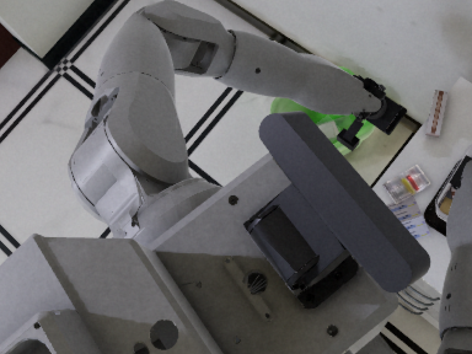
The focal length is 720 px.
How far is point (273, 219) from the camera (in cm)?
60.5
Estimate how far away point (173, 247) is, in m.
0.687
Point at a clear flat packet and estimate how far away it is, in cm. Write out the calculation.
Position in the image: (403, 186)
Edge pixels: (389, 194), (423, 174)
Span in the image = √((423 − 389)² + (194 − 174)²) = 39 px
Real span ≈ 9.2 cm
Distance = focal length × real span ÷ span in the image = 720 × 9.2 ÷ 39 = 169.8 cm
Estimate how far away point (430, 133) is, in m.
1.675
